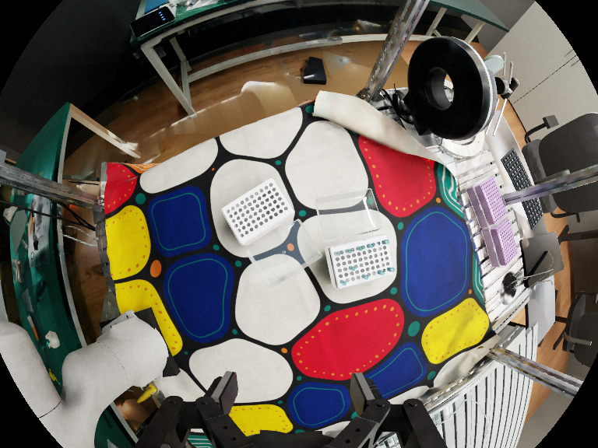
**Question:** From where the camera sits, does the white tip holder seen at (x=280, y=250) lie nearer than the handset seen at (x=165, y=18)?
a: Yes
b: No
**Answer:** a

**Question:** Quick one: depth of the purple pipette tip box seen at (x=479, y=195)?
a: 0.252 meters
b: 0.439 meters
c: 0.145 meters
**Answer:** b

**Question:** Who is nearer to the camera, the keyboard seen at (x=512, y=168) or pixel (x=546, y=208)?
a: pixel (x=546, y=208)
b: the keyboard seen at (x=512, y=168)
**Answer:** b

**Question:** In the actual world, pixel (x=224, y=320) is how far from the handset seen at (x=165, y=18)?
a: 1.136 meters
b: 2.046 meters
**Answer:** a

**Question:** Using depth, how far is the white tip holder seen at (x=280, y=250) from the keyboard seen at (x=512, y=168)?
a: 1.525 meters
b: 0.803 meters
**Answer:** b

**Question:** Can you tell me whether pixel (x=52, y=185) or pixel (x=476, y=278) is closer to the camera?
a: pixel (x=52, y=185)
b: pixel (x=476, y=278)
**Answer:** a

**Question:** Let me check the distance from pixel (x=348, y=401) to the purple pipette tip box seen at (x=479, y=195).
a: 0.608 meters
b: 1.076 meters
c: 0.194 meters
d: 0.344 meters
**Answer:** a

